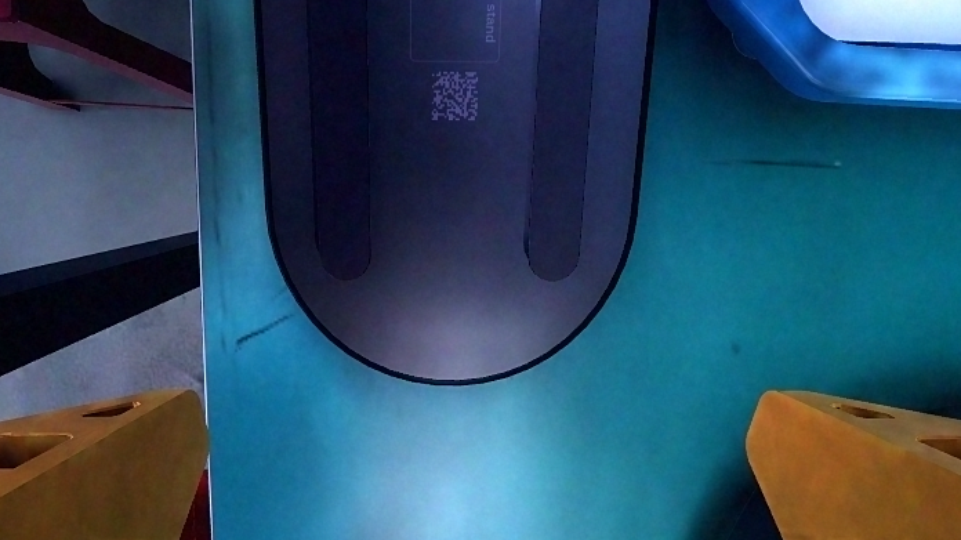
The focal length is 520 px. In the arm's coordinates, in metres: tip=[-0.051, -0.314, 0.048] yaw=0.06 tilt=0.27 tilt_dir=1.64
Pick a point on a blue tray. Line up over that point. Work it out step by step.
Blue tray: pixel (811, 68)
Spot straight below the gripper: (465, 337)
Error right in the picture ≈ 0.080 m
Error up in the picture ≈ 0.063 m
Picture right, in the arm's axes = (cos(yaw), sin(yaw)) = (cos(0.06), sin(0.06)) = (0.998, 0.060)
Picture up, in the arm's axes = (-sin(yaw), cos(yaw)) = (-0.060, 0.998)
Move = error right · picture right + error up · picture up = 0.080 · (0.998, 0.060) + 0.063 · (-0.060, 0.998) = (0.076, 0.068) m
Target = tip + move = (-0.051, -0.314) + (0.076, 0.068) = (0.025, -0.246) m
Distance to move = √(0.076² + 0.068²) = 0.102 m
Lined up before moving (within 0.02 m)? 0.102 ≥ 0.02, so no
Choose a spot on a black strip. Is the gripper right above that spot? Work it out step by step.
Black strip: pixel (341, 198)
Spot straight below the gripper: (465, 337)
Error right in the picture ≈ -0.030 m
Error up in the picture ≈ 0.035 m
Picture right, in the arm's axes = (cos(yaw), sin(yaw)) = (cos(0.06), sin(0.06)) = (0.998, 0.060)
Picture up, in the arm's axes = (-sin(yaw), cos(yaw)) = (-0.060, 0.998)
Move = error right · picture right + error up · picture up = -0.030 · (0.998, 0.060) + 0.035 · (-0.060, 0.998) = (-0.032, 0.033) m
Target = tip + move = (-0.051, -0.314) + (-0.032, 0.033) = (-0.083, -0.281) m
Distance to move = √((-0.032)² + 0.033²) = 0.046 m
Lined up (within 0.02 m)? 0.046 ≥ 0.02, so no
